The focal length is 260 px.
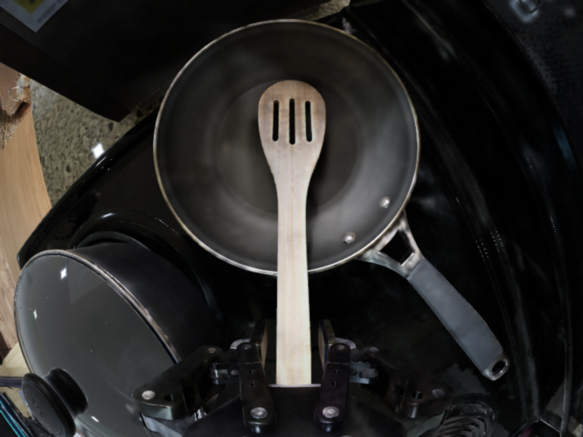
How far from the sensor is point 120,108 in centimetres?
25.0

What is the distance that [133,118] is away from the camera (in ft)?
0.97

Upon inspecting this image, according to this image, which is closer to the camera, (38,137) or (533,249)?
(533,249)

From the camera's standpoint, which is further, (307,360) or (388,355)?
(307,360)

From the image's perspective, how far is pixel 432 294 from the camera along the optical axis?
16.8cm

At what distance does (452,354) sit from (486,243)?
0.446 ft

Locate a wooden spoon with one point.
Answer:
(303, 161)

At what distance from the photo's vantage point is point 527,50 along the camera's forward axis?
8.5 cm

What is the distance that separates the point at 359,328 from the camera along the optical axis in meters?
0.24

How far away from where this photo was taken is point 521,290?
223 millimetres

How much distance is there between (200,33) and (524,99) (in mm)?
320

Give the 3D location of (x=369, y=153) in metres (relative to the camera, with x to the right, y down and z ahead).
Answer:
(0.069, -0.058, 0.220)

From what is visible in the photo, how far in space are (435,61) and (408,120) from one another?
2.89 inches

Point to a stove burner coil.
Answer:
(486, 418)

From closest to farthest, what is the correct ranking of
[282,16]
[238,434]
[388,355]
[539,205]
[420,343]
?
[238,434] → [388,355] → [539,205] → [420,343] → [282,16]

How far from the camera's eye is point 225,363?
0.12 m

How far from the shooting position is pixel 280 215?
19.0 cm

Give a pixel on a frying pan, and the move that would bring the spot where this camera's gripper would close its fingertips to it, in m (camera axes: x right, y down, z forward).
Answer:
[222,148], offset (-0.062, -0.144, 0.044)

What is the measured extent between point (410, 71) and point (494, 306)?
28.9cm

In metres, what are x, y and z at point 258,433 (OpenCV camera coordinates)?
(-0.012, 0.076, 0.070)
